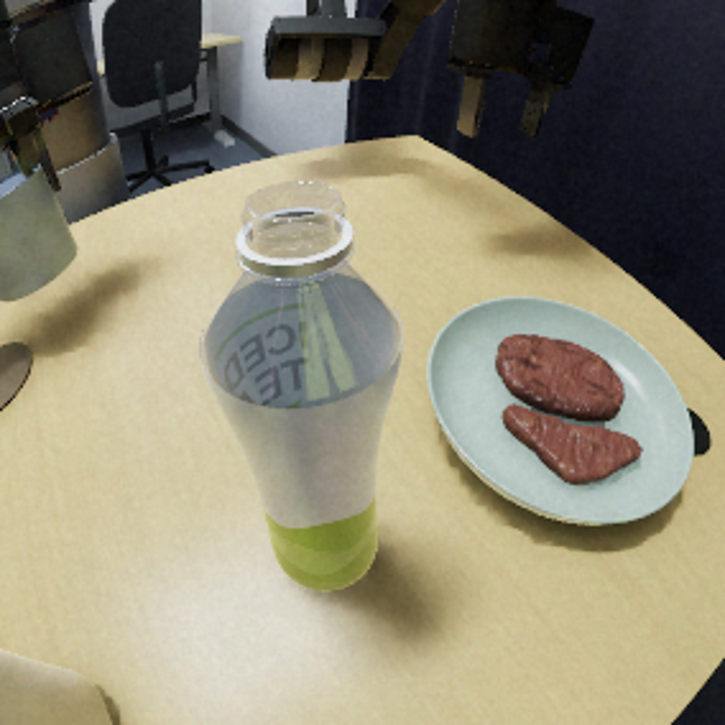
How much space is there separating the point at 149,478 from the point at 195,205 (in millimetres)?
407

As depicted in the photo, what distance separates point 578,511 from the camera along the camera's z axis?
0.902 ft

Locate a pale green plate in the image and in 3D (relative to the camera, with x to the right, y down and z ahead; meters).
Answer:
(659, 407), at (0.248, 0.027, 0.337)

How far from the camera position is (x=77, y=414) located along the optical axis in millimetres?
339

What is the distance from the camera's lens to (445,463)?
31.2 cm

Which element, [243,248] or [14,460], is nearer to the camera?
[243,248]

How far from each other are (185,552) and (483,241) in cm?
44.5

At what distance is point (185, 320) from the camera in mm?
414

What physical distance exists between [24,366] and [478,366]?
0.420 meters

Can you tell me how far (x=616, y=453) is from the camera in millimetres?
299

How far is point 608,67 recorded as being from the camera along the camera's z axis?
715 millimetres

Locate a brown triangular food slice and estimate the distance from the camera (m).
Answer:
(585, 453), 0.300 m

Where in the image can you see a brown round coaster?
(8,371)

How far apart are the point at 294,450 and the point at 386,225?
0.440m

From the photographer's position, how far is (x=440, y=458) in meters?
0.315

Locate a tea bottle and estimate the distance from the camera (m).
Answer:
(307, 361), 0.122 m

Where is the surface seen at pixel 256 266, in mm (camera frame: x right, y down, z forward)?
(-26, -24, 113)

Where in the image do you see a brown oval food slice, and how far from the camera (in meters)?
[542, 384], 0.344 meters

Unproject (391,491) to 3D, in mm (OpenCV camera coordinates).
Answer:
(19, 84, 296)

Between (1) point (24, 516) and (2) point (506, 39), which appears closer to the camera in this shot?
(1) point (24, 516)

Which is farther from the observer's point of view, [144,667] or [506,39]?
[506,39]

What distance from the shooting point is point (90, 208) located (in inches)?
24.85

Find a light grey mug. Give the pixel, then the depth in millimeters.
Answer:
(24, 251), 320 millimeters
